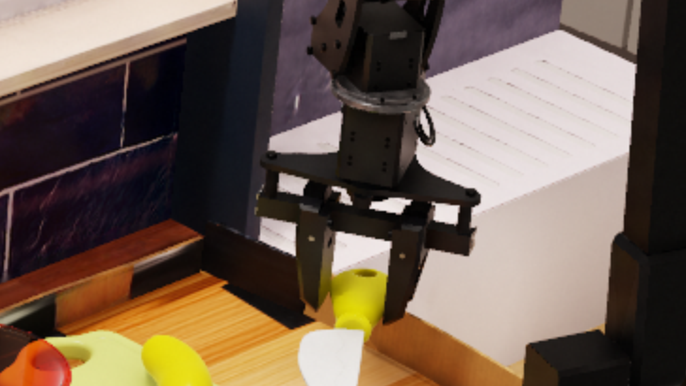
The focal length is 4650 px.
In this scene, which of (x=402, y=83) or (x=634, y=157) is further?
(x=402, y=83)

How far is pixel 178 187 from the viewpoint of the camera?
2.295m

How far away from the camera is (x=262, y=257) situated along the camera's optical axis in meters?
2.234

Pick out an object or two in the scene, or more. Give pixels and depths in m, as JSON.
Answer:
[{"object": "knife", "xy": [349, 292], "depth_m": 2.135}, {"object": "low brown wall", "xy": [63, 298], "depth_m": 2.186}]

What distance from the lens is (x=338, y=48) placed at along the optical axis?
2078mm

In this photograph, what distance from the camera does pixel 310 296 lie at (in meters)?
2.130

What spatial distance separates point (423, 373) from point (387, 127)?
151 mm

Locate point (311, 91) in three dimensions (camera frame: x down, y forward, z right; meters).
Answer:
(-0.053, 2.412, -0.016)

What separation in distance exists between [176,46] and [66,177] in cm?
8.6

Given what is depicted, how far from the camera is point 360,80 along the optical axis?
2080 millimetres

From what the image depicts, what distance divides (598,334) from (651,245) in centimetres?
5.2

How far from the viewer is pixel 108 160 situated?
2252 mm

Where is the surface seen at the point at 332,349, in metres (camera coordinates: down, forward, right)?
(0.070, 2.096, -0.005)

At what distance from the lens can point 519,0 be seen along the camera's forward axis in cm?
252.0

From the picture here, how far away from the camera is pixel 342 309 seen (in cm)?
212.4

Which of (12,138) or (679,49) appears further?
(12,138)

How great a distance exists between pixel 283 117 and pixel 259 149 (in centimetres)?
15.1

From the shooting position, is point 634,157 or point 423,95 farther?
point 423,95
